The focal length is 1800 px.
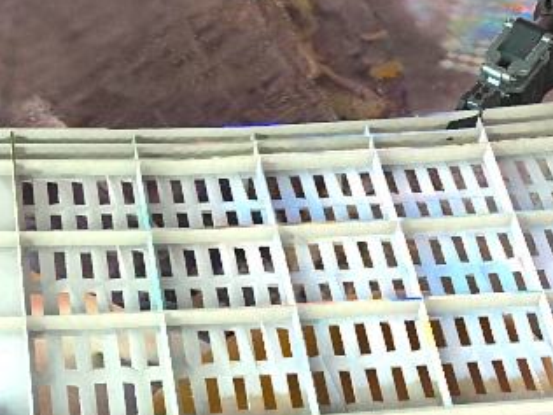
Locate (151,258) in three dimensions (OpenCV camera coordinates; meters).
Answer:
(-0.080, 0.033, 1.165)

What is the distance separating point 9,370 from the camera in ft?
3.592

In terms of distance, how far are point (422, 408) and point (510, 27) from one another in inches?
14.57

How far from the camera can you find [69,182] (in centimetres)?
122.3

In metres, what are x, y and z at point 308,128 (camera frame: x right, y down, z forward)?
(0.023, -0.055, 1.265)

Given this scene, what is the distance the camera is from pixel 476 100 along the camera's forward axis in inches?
50.89

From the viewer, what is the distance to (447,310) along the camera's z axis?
1155 mm

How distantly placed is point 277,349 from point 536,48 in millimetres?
340

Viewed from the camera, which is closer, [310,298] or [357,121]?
[310,298]

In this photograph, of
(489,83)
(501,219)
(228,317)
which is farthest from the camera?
(489,83)

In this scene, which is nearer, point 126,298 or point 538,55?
point 126,298

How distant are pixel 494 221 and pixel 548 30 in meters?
0.187

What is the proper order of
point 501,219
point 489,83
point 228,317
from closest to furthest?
point 228,317
point 501,219
point 489,83

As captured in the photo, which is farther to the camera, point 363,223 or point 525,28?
point 525,28

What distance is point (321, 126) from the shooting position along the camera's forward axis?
1.266m

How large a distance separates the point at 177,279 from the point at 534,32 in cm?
34.6

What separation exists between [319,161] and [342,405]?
0.217 m

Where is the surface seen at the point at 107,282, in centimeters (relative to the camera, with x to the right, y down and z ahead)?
(-10.7, 4.8, 115.1)

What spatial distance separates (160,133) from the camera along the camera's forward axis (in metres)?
1.250

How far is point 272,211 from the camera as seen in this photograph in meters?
1.196

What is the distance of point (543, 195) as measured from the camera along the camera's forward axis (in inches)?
49.08

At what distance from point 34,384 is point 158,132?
234 mm

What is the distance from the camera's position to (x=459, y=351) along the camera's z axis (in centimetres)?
113.2
